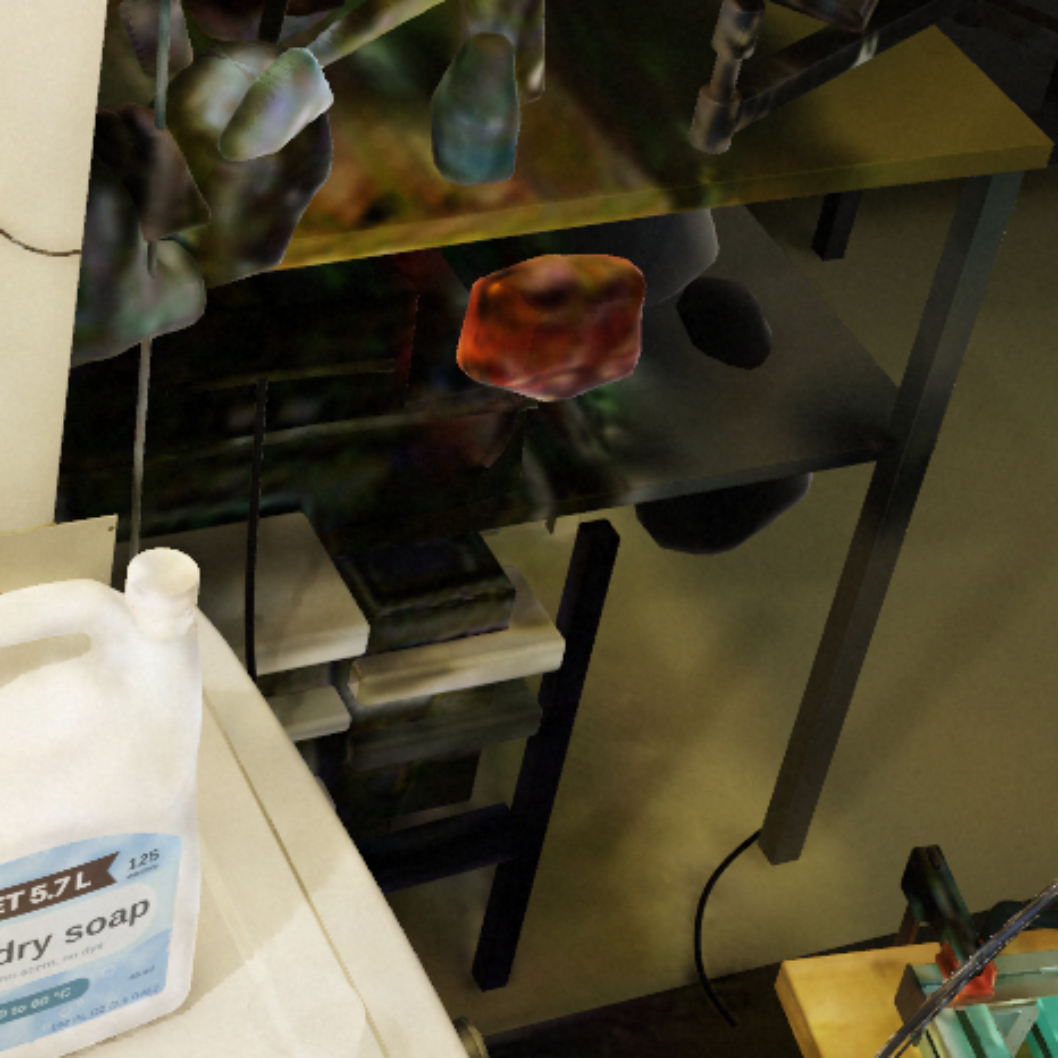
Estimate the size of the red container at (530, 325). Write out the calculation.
Real span ~ 14.3 cm
Edge pixels: (465, 317), (639, 334)
Apparent span = sqrt((639 - 465)**2 + (334 - 317)**2) = 175 px
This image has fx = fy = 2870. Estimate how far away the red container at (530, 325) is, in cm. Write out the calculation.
Distance from the camera = focal length * real span / apparent span = 2870 * 14.3 / 175 = 234.5 cm
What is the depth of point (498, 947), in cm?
287.7
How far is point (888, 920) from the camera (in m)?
3.080
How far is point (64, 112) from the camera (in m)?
1.680
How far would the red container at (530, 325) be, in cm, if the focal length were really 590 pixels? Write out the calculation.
Distance from the camera = focal length * real span / apparent span = 590 * 14.3 / 175 = 48.2 cm
